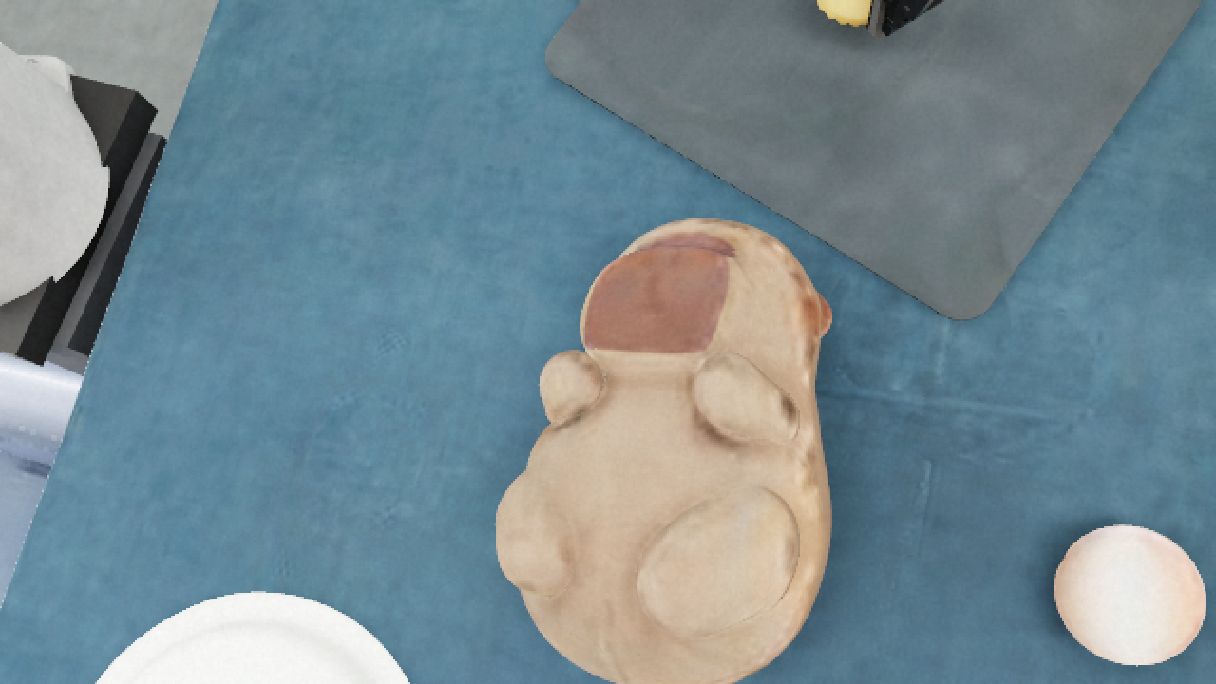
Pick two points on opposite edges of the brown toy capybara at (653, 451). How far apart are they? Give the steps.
True size ≈ 12.8 cm
Edge pixels: (532, 451), (822, 451)
Size in the image = 822 - 532 = 290 px
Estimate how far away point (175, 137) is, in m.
0.689
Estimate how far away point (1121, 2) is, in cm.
62.2
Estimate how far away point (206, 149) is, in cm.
68.3
